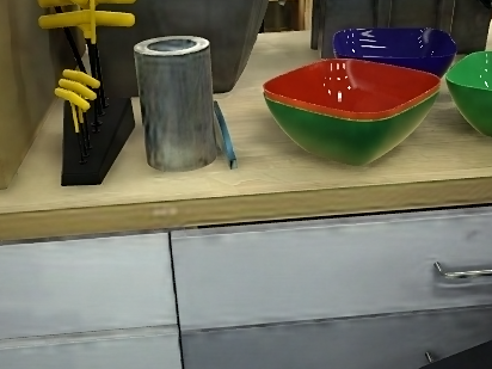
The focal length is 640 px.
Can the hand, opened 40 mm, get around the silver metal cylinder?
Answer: no
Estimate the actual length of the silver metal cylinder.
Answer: 179 mm
